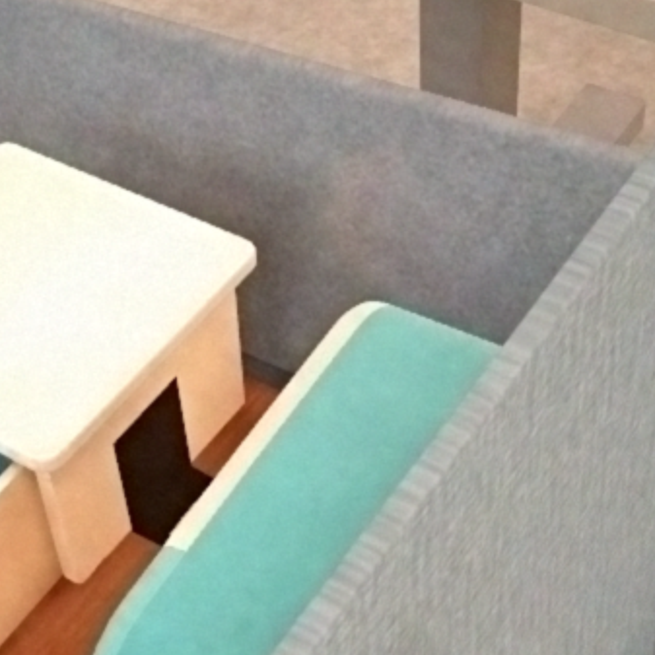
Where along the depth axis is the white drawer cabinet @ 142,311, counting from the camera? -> 77.2 cm
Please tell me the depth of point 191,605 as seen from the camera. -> 60.6 cm
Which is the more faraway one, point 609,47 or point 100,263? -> Point 609,47
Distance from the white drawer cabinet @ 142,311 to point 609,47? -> 140.7 cm
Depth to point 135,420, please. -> 78.0 cm
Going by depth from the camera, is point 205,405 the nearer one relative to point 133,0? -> Yep
